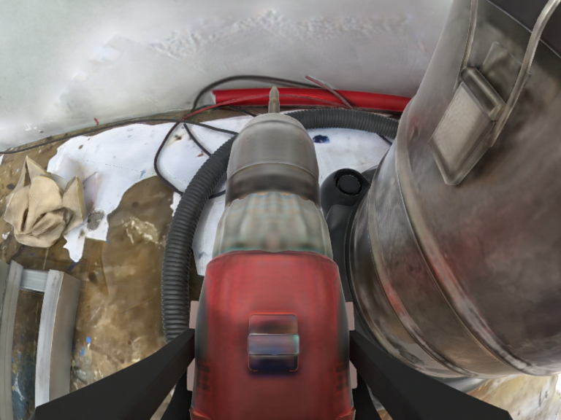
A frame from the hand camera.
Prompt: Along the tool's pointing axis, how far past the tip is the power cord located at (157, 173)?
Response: The axial distance from the jaws to the power cord located at (157, 173) is 38.2 centimeters.

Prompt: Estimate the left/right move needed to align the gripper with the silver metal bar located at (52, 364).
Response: Laterally, the silver metal bar located at (52, 364) lies away from the gripper tips by 33.0 centimeters left.

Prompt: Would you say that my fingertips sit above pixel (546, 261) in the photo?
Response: No.

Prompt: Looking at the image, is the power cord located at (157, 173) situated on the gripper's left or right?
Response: To bring the tool in line with the power cord located at (157, 173), nudge it left.

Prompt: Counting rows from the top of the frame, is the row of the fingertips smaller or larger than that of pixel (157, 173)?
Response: The row number is larger for the fingertips.

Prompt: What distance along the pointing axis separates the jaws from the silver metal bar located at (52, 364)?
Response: Looking down the gripper's axis, the fingertips are behind the silver metal bar located at (52, 364) by 8.6 centimeters.

